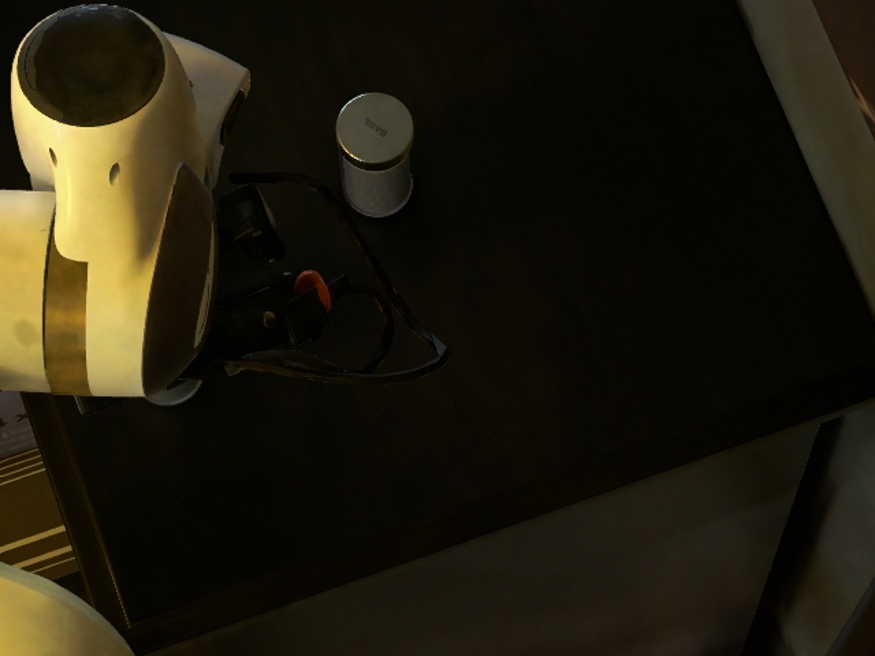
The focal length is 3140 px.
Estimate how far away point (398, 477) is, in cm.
184.2
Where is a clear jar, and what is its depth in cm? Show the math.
Location: (376, 204)
Edge pixels: (341, 185), (414, 180)
Apparent size = sqrt((414 - 341)^2 + (185 - 180)^2) = 73 px
True size ≈ 4.3 cm
Depth = focal length * true size / apparent size = 3140 * 4.3 / 73 = 185.0 cm
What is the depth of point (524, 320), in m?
1.875
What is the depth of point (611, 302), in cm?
187.8
